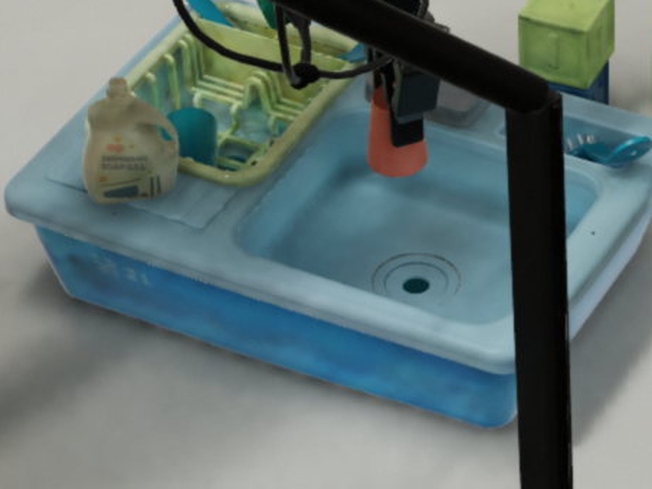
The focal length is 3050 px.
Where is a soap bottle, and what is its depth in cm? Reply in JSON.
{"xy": [111, 167], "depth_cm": 200.2}
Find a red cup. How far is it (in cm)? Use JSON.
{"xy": [379, 115], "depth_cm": 200.9}
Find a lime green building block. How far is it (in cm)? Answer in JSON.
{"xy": [547, 46], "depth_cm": 218.1}
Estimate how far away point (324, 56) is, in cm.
214.2
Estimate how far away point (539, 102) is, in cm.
145.8
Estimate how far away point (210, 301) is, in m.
2.006
